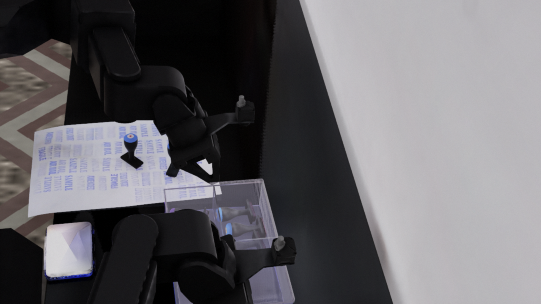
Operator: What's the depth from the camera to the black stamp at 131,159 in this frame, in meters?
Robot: 1.24 m
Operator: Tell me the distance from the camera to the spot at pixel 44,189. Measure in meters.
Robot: 1.19 m
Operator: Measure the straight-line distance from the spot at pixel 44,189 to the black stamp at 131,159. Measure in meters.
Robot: 0.15 m
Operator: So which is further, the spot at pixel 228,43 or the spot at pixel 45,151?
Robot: the spot at pixel 228,43
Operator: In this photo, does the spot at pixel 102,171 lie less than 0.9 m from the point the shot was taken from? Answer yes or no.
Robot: no
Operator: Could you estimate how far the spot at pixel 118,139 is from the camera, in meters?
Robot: 1.29 m
